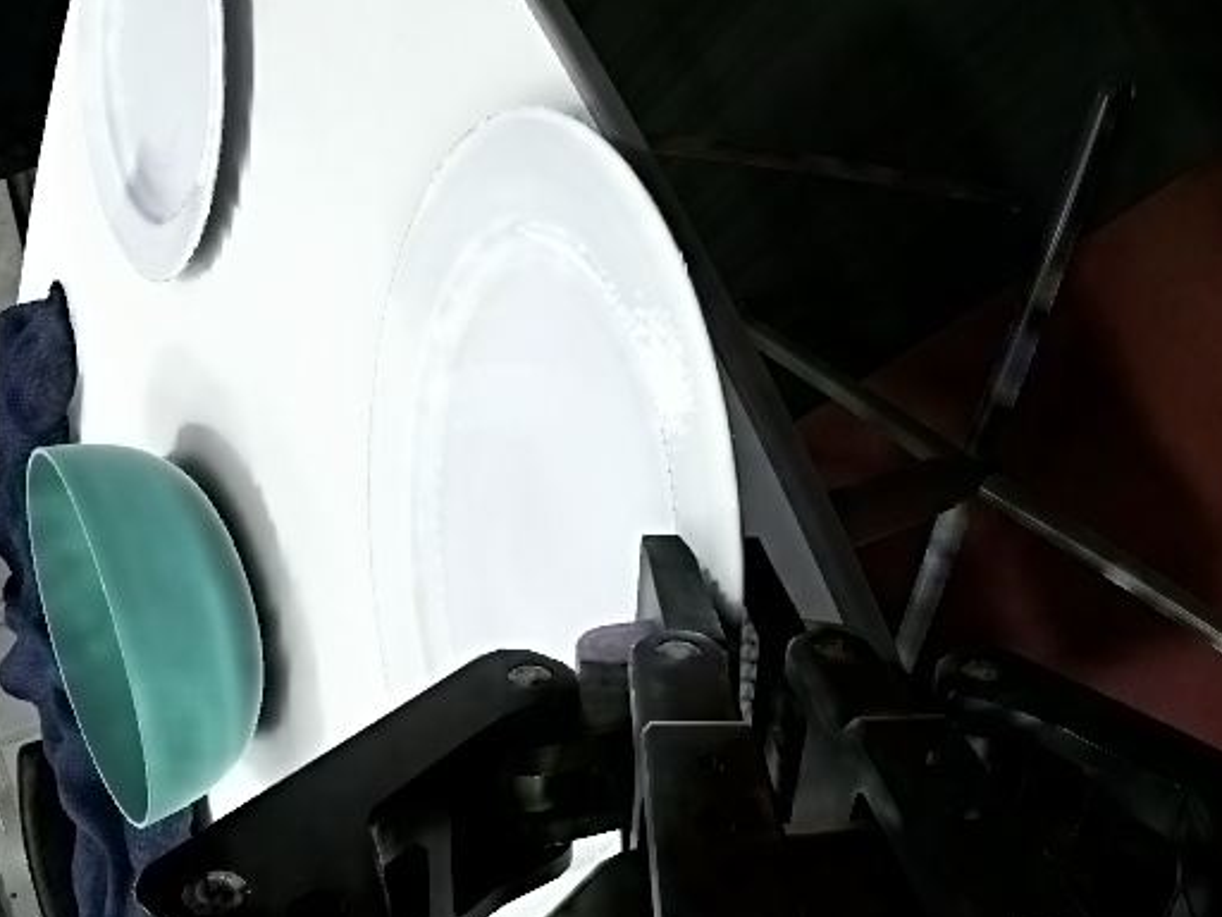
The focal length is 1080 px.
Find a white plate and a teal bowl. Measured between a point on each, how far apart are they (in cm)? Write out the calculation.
White plate: at (127, 111), depth ≈ 43.3 cm
Teal bowl: at (163, 662), depth ≈ 38.5 cm
Offset in the image plane ≈ 24.4 cm
Depth offset = 43.3 - 38.5 = 4.8 cm
Straight-line distance = √(offset in the image plane² + depth offset²) = √(24.4² + 4.8²) = 24.9 cm
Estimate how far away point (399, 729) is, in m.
0.11
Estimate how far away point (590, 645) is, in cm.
14.2
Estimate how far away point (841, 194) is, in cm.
96.0
